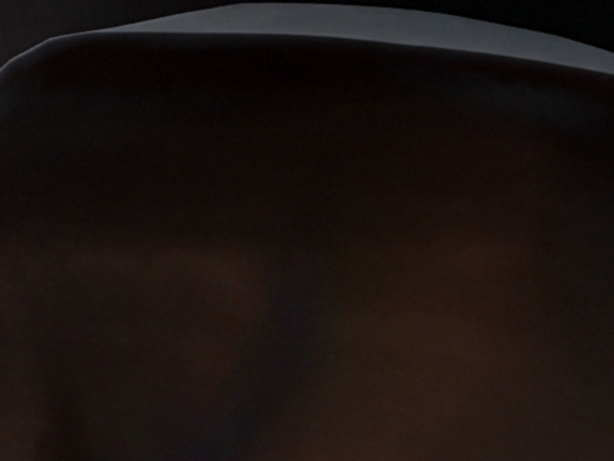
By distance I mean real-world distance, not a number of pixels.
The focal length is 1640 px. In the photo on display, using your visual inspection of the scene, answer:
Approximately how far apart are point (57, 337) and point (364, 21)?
0.334m

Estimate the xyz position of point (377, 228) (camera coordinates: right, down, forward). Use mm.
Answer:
(22, -1, 503)

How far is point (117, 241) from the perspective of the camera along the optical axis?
0.500 metres

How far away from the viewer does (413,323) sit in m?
0.504

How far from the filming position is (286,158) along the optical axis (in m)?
0.530

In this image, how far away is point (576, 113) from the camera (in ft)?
1.828

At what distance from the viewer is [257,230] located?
50.3cm

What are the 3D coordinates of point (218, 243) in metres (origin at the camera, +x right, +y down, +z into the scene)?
(-0.027, 0.004, 0.499)

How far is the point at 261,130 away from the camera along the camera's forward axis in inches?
21.31

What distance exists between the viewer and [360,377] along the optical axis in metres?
0.509

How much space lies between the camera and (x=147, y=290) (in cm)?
49.8

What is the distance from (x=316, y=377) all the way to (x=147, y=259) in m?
0.064

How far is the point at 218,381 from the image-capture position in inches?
20.04

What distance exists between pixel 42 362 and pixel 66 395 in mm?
13

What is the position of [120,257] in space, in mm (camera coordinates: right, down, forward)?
(-56, 8, 496)
